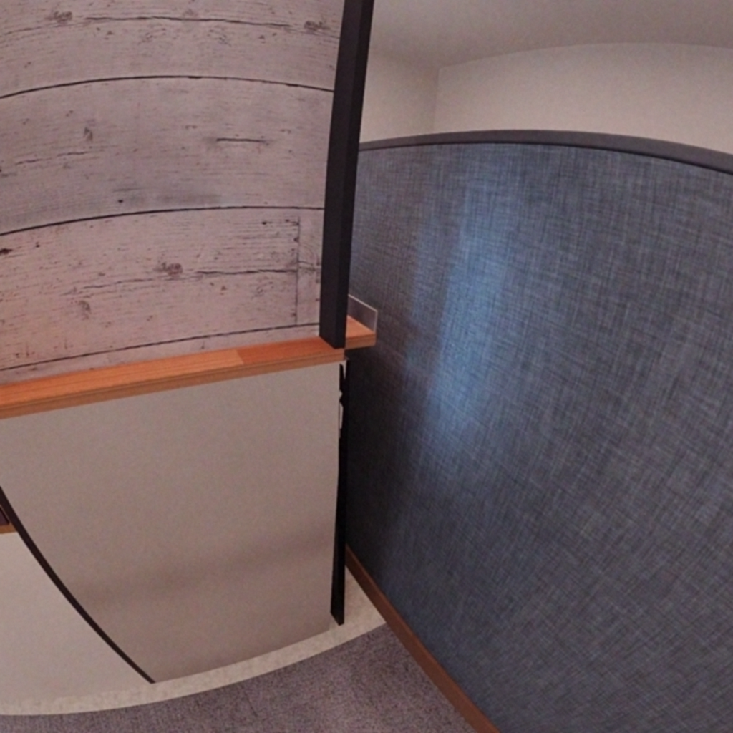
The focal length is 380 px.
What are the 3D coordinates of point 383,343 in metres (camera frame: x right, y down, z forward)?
(0.022, -0.030, 0.491)

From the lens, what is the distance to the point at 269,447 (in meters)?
0.34

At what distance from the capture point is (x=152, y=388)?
25.7cm

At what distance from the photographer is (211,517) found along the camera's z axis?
1.103ft

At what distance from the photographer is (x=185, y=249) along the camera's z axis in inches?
10.25

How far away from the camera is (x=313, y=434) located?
0.36 meters

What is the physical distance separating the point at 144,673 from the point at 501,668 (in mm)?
539

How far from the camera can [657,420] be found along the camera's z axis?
0.20m

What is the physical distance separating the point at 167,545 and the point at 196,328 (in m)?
0.23

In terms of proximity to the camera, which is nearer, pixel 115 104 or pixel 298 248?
pixel 115 104

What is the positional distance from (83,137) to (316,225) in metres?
0.21

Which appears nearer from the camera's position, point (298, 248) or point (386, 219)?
point (298, 248)

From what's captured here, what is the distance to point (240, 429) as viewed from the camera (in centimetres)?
31.5

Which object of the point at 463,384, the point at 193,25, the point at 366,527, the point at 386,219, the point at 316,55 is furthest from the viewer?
the point at 366,527

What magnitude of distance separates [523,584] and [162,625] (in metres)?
0.45

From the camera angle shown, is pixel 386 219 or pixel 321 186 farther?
pixel 386 219

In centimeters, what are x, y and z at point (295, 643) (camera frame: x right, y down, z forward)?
(-12.8, 49.8, 54.3)

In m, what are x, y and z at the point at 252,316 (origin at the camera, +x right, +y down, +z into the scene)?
(-0.099, -0.043, 0.315)

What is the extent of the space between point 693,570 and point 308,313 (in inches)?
15.48

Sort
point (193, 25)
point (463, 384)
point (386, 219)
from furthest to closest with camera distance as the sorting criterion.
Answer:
point (386, 219), point (463, 384), point (193, 25)

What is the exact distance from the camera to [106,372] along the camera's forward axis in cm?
25.2

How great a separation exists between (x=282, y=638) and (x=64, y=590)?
14.85 inches

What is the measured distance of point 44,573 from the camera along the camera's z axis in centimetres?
24.8
